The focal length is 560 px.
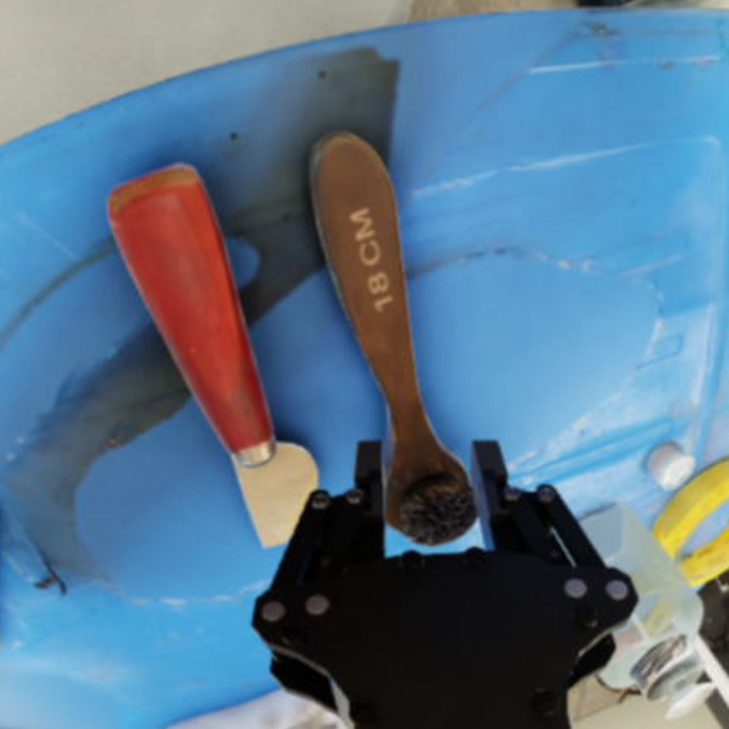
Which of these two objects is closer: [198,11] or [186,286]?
[186,286]

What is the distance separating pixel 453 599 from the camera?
120mm

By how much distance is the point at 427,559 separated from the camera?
131 mm

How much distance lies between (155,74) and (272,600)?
403 mm

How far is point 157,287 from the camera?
15.9 centimetres

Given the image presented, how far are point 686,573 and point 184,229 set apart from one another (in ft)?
1.197

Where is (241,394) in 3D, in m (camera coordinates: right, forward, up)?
(-0.041, 0.186, -0.010)

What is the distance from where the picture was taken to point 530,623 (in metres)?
0.111

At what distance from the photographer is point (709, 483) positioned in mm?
287

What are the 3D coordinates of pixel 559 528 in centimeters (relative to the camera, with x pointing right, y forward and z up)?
(5.2, 14.1, -4.5)

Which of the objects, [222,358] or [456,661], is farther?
[222,358]

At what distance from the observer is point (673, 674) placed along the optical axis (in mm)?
205

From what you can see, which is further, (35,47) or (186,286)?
(35,47)

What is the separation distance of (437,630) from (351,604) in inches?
0.81

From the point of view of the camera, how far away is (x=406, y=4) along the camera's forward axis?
38.9cm

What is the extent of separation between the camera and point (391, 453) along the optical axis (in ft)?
0.732

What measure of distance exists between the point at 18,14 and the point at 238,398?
0.394 meters
